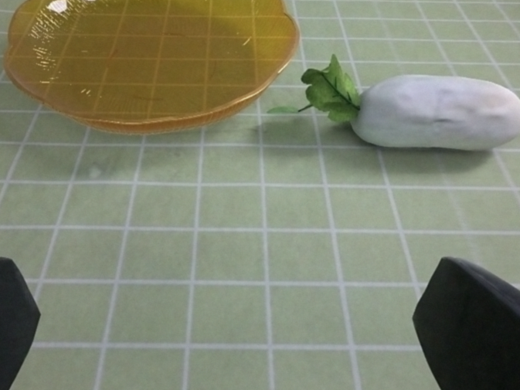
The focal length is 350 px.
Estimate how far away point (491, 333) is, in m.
0.062
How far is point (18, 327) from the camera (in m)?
0.079
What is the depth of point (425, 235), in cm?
24.0
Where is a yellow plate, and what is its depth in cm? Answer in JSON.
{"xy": [197, 26], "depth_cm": 35.8}
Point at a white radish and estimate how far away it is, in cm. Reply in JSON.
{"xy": [390, 117], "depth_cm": 24.1}
